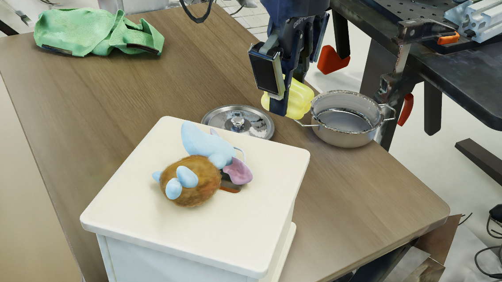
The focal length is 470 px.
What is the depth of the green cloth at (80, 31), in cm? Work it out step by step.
Physical size ≈ 18.6 cm
Edge pixels: (33, 33), (157, 30)
Apparent size = √((157 − 33)² + (33 − 30)²) = 124 px
Depth = focal length × physical size ÷ apparent size = 470 × 18.6 ÷ 124 = 70.5 cm
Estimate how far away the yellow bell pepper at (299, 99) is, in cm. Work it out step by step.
Physical size ≈ 4.3 cm
Edge pixels: (295, 119), (303, 84)
Apparent size = √((303 − 295)² + (119 − 84)²) = 36 px
Depth = focal length × physical size ÷ apparent size = 470 × 4.3 ÷ 36 = 56.1 cm
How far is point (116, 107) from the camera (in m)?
0.644
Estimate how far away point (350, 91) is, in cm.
66.3
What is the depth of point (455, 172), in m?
1.692
